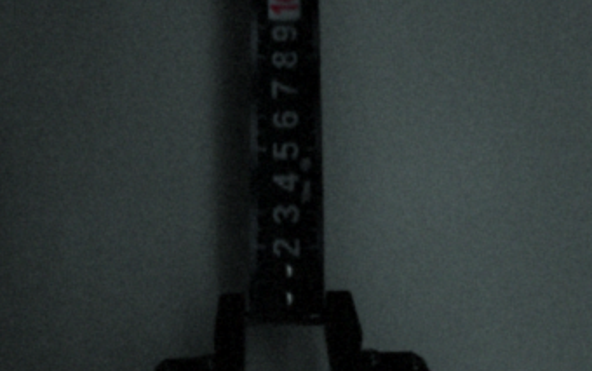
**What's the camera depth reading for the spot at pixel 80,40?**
9.0 inches

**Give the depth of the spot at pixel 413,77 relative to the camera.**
9.2 inches

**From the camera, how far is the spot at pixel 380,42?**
9.4 inches

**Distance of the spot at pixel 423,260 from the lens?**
8.6 inches

